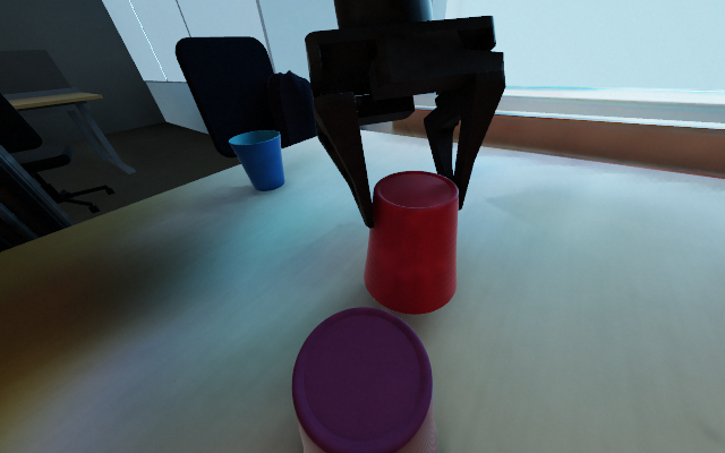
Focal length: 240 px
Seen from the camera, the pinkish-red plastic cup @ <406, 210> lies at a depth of 132 mm.
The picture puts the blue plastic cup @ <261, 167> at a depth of 367 mm.
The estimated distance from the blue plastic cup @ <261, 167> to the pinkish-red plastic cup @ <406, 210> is 308 mm.
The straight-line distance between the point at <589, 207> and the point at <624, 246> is 77 mm.
